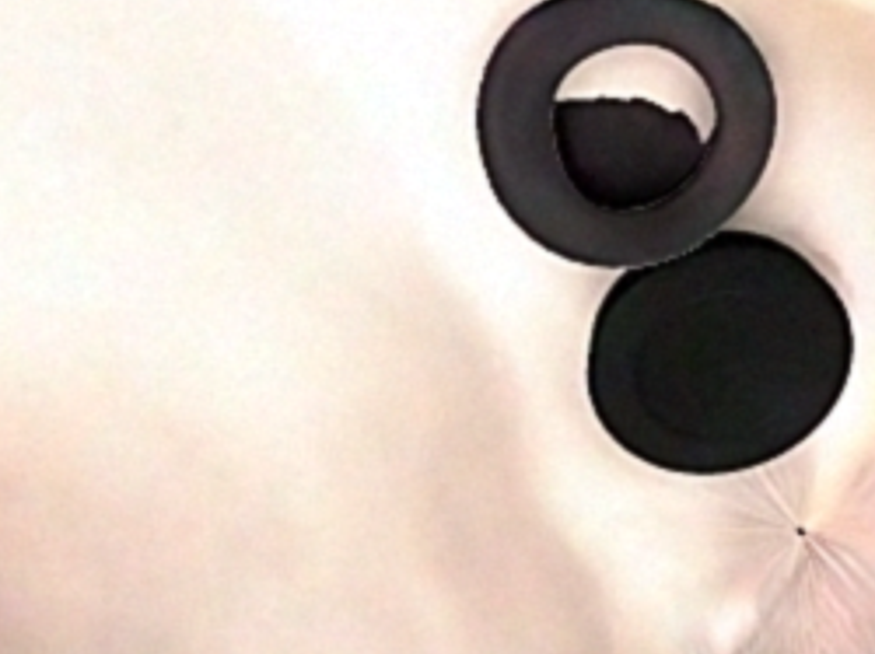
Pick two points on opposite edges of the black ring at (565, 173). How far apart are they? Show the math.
Real span ~ 9.3 cm
Edge pixels: (476, 125), (776, 125)
Span in the image = 776 - 476 = 300 px
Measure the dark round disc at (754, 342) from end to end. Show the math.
Real span ~ 9.4 cm
Edge pixels: (592, 409), (843, 306)
Span in the image = sqrt((843 - 592)**2 + (409 - 306)**2) = 271 px
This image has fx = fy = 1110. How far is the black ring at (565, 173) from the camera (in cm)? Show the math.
Distance from the camera = focal length * real span / span in the image = 1110 * 9.3 / 300 = 34.4 cm
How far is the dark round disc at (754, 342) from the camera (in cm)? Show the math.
Distance from the camera = focal length * real span / span in the image = 1110 * 9.4 / 271 = 38.5 cm
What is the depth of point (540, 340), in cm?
40.9
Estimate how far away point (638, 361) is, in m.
0.38
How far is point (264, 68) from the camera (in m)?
0.33
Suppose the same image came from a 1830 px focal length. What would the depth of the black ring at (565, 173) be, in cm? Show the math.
Distance from the camera = focal length * real span / span in the image = 1830 * 9.3 / 300 = 56.7 cm
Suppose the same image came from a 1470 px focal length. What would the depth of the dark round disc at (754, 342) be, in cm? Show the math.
Distance from the camera = focal length * real span / span in the image = 1470 * 9.4 / 271 = 51.0 cm
